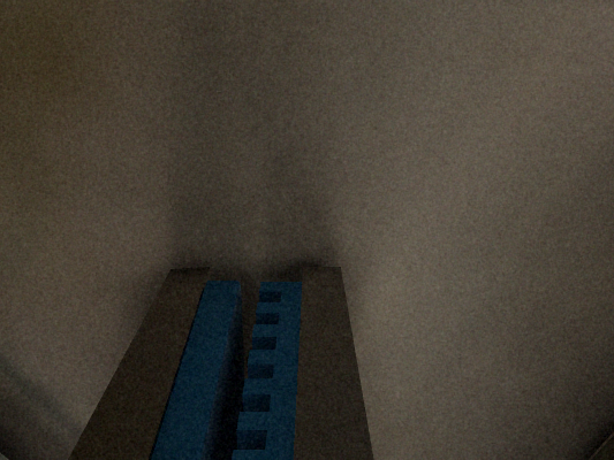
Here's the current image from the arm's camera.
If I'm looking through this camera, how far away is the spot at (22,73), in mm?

About 61 millimetres.

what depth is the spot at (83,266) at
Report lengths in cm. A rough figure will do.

About 7 centimetres.

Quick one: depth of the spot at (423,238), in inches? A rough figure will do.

About 3 inches.

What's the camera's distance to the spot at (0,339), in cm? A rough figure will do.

About 7 centimetres.

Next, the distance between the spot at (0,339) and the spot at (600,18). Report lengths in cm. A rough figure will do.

About 6 centimetres.

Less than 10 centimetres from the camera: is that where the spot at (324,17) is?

Yes.

